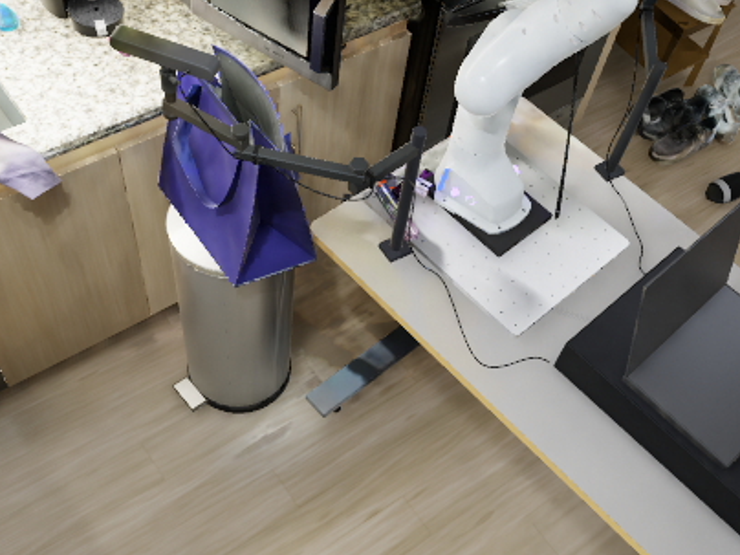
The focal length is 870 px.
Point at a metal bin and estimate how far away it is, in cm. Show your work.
Location: (220, 354)
Opposite edges: (179, 309), (293, 309)
Apparent size = 293 - 179 = 114 px
Physical size ≈ 26.9 cm
Depth = focal length × physical size / apparent size = 870 × 26.9 / 114 = 205.3 cm
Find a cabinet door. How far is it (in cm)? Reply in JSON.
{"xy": [77, 295], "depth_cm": 212.8}
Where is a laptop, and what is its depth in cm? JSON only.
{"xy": [724, 381], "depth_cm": 161.6}
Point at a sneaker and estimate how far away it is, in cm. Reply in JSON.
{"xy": [678, 143], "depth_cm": 313.6}
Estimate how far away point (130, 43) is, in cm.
134.4
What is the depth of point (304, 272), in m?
2.673
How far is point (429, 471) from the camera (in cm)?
237.1
